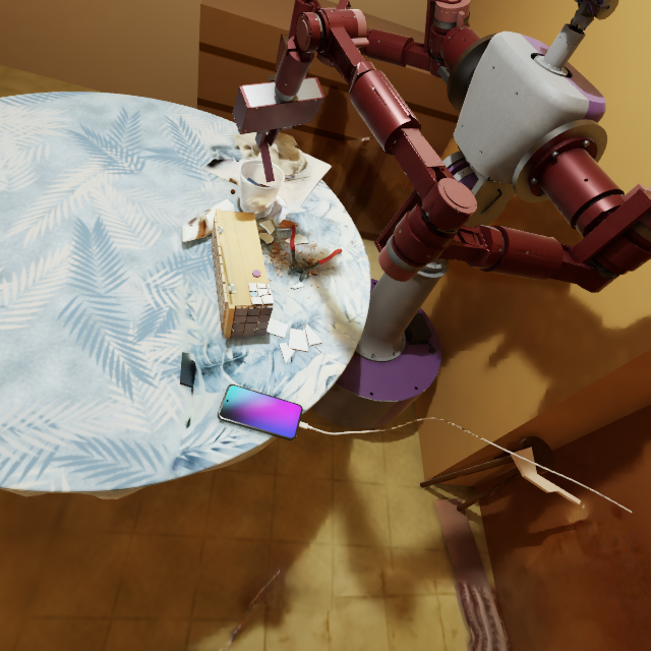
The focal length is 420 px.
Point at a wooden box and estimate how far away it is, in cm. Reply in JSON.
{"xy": [247, 305], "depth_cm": 81.8}
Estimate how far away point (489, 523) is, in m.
1.541
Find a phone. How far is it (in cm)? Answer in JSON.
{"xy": [278, 423], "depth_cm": 79.5}
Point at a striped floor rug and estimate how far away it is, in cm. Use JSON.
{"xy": [461, 544], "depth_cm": 148.9}
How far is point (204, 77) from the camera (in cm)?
163.6
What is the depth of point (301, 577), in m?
1.312
